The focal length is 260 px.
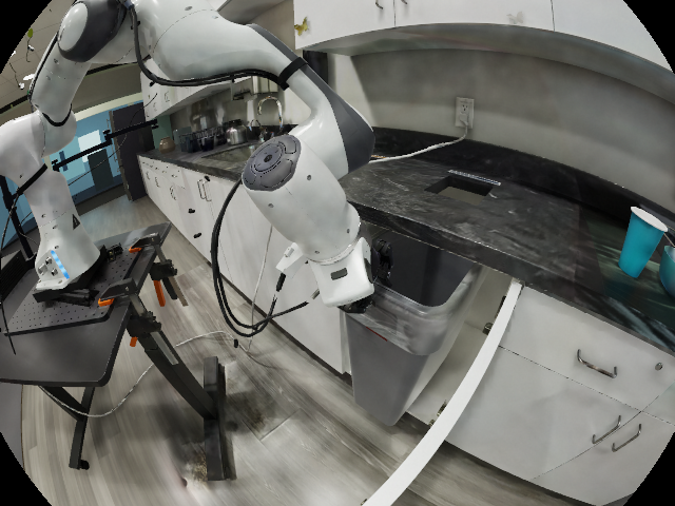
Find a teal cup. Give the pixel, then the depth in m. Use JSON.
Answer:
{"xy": [633, 267], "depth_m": 0.269}

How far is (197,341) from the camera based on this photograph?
1.281 meters

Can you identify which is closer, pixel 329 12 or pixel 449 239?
pixel 449 239

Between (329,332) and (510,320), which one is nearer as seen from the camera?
(510,320)

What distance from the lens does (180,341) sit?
1271 millimetres

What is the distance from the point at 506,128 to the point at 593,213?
1.370ft

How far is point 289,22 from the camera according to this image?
3.563ft

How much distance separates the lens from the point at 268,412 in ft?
3.127

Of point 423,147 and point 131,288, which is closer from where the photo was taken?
point 131,288

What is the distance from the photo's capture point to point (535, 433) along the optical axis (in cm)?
44.0

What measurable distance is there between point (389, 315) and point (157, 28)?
572 millimetres

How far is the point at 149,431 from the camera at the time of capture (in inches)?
30.79

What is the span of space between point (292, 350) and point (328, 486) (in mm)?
693

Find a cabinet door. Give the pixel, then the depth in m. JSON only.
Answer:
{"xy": [471, 378], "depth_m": 0.250}

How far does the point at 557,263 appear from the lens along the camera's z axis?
0.339 meters

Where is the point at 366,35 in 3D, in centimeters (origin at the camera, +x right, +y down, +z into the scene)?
(9.4, -70.2, 64.1)

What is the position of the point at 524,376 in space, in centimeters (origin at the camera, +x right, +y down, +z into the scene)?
(40.9, 27.0, 42.8)

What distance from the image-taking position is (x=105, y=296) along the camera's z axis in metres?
0.378

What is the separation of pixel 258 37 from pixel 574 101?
0.929 metres
